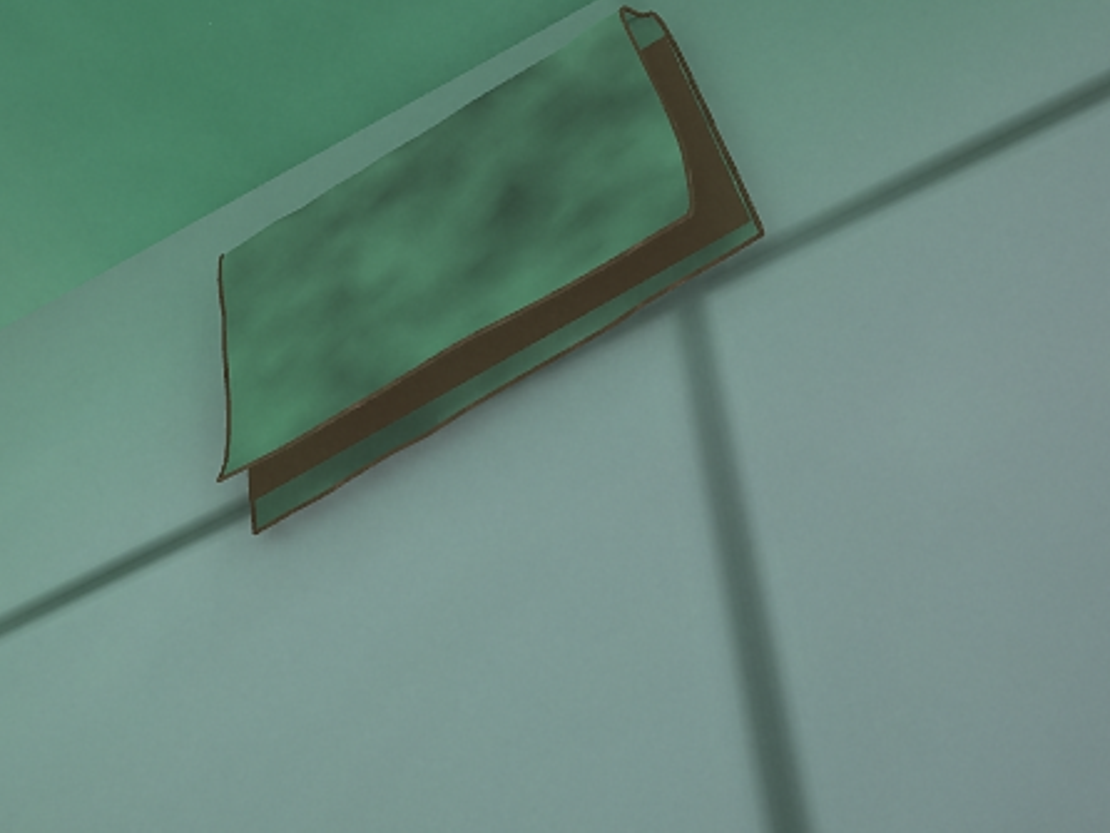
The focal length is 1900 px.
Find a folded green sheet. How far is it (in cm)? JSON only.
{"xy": [314, 314], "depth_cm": 23.6}
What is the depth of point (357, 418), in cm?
22.0
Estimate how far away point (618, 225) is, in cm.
21.1
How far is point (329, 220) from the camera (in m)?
0.249
